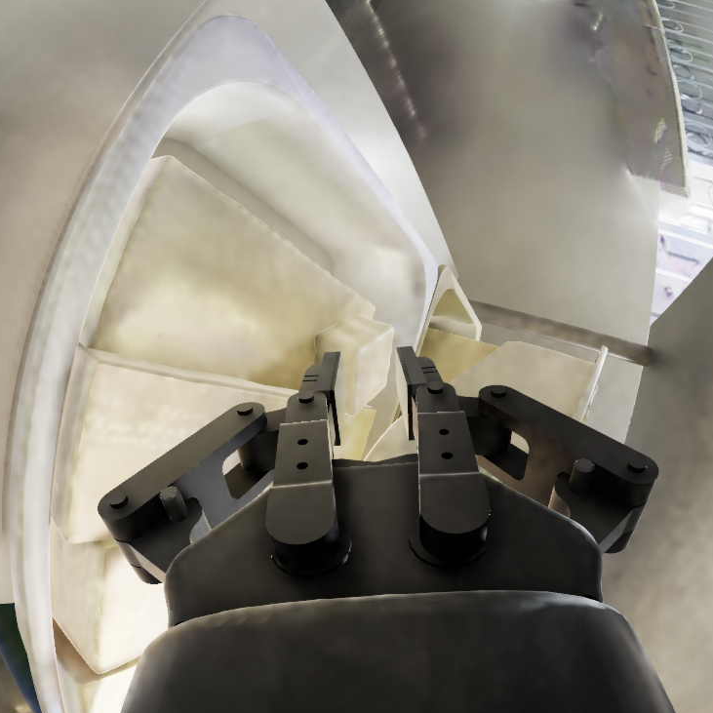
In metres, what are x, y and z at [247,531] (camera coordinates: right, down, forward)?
(-0.022, 0.035, 0.070)

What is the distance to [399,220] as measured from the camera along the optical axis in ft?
0.850

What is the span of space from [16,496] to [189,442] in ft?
0.240

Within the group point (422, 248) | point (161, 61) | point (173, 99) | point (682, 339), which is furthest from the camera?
point (682, 339)

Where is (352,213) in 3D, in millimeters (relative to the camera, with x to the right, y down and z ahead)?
(-3, -101, 261)

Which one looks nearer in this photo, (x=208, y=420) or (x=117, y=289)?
(x=117, y=289)

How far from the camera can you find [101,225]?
0.310ft

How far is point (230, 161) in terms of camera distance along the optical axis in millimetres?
216

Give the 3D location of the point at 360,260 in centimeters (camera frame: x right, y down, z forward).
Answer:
(0.3, -8.8, 35.0)

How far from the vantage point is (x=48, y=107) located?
4.57 inches

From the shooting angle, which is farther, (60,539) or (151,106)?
(60,539)

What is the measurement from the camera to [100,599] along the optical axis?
10.9cm

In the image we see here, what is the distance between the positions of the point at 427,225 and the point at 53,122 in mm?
522

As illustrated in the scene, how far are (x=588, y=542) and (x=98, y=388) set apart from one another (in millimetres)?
131

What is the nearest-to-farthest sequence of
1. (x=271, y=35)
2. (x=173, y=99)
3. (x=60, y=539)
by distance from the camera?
(x=173, y=99)
(x=60, y=539)
(x=271, y=35)

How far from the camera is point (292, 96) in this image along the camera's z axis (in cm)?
14.1

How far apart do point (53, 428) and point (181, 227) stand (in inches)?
3.28

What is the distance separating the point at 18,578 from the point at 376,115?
1.520 feet

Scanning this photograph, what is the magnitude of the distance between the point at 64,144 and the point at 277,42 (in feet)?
0.591

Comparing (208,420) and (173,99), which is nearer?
(173,99)

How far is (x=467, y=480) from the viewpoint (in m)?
0.067

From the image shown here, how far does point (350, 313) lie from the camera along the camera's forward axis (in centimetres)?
25.5

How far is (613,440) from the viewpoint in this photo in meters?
0.080
